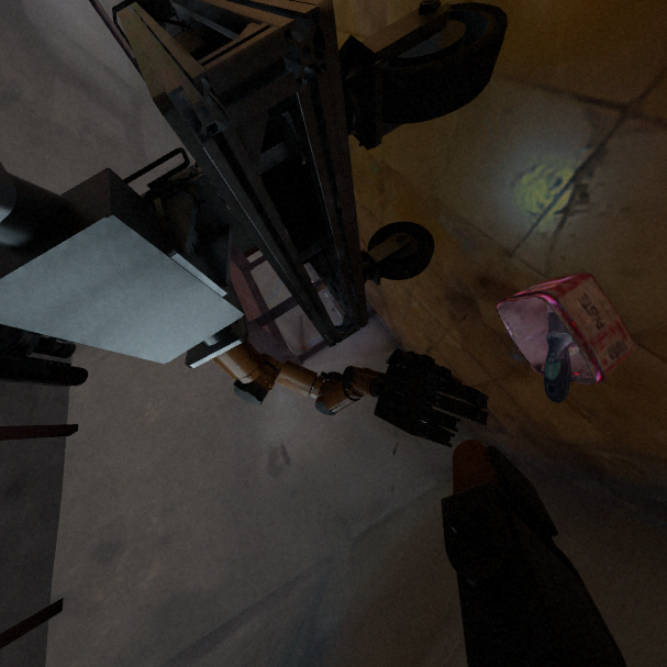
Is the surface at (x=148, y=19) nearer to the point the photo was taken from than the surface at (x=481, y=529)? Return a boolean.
false

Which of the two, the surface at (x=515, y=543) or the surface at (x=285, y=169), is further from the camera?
surface at (x=285, y=169)

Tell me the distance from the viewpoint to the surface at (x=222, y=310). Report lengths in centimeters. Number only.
53.6

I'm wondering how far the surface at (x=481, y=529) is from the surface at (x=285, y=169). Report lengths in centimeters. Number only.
55.2

